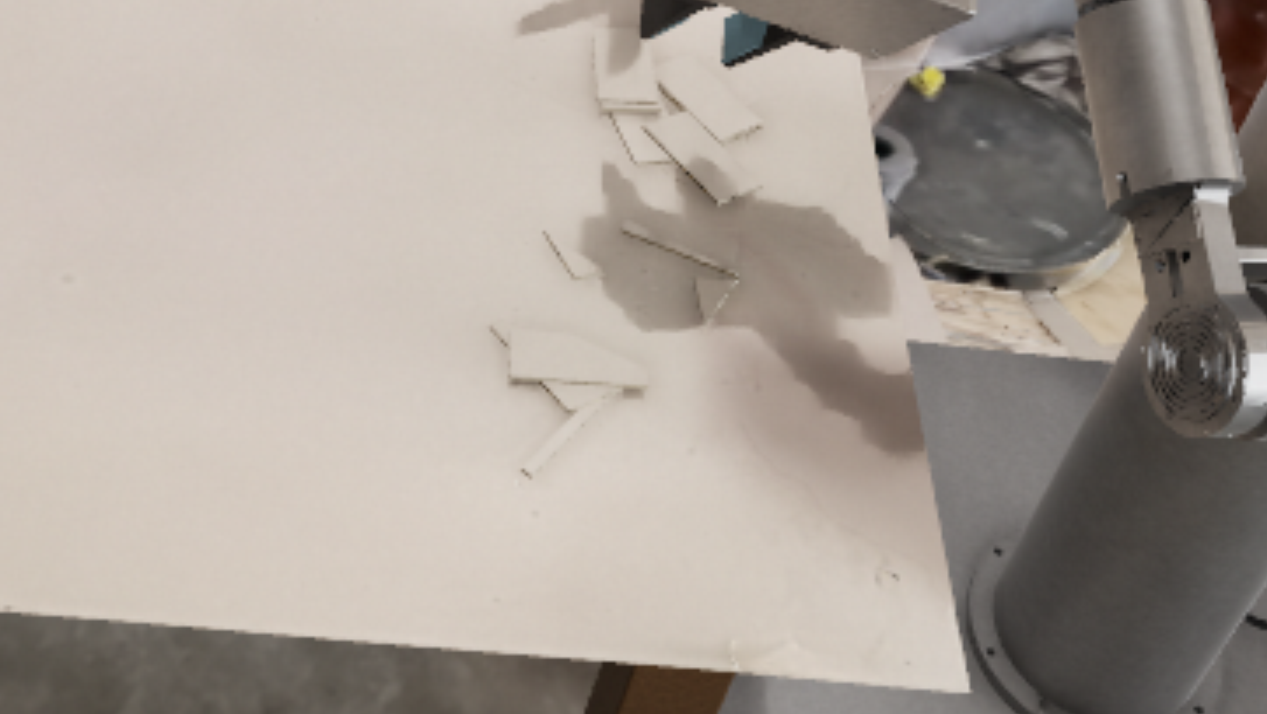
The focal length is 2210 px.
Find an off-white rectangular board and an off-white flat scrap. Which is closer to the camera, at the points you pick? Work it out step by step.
Off-white rectangular board: at (698, 159), depth ≈ 131.6 cm
Off-white flat scrap: at (568, 358), depth ≈ 116.6 cm
Depths: 116.6 < 131.6
Closer: off-white flat scrap
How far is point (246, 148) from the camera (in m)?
1.247
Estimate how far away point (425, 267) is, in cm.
120.6
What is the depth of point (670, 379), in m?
1.180
